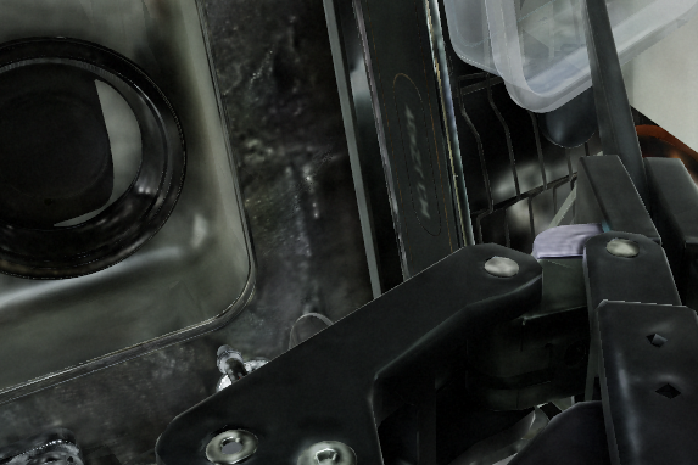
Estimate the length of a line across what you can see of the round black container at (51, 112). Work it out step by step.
Actual size ≈ 18.2 cm
Opposite edges: (79, 39), (79, 277)
Size in pixels = 277 - 39 = 238 px
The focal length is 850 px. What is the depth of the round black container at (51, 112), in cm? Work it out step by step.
Depth = focal length · actual size / size in pixels = 850 · 18.2 / 238 = 65.0 cm
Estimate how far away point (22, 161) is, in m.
0.647
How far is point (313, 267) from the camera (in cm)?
63.6
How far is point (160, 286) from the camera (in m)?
0.686
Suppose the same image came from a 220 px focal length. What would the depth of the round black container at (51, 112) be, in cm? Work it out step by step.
Depth = focal length · actual size / size in pixels = 220 · 18.2 / 238 = 16.8 cm
